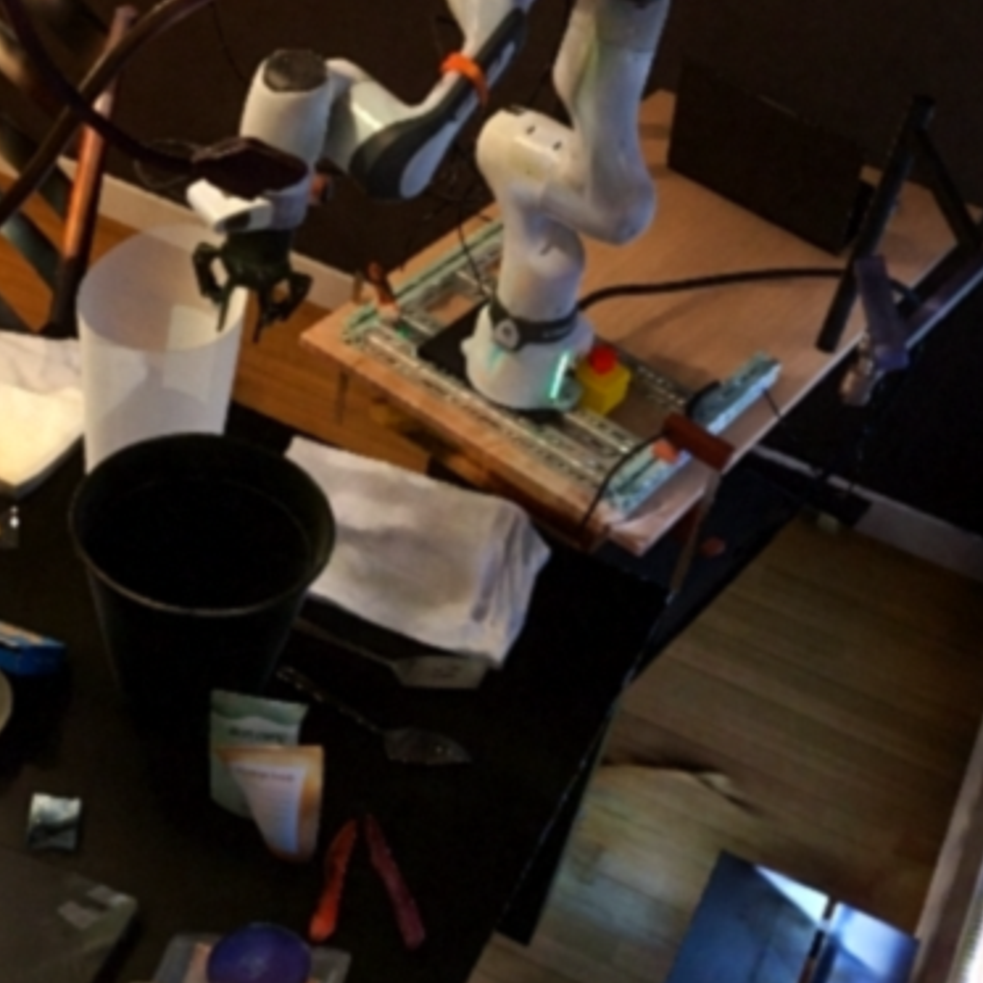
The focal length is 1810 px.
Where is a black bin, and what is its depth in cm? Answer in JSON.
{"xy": [175, 570], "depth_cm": 211.9}
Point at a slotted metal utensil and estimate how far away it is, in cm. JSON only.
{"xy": [430, 670], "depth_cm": 218.3}
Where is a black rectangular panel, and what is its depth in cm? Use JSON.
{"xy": [791, 196], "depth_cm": 293.3}
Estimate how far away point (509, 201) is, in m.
2.330
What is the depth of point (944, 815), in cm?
317.9
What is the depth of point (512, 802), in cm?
208.3
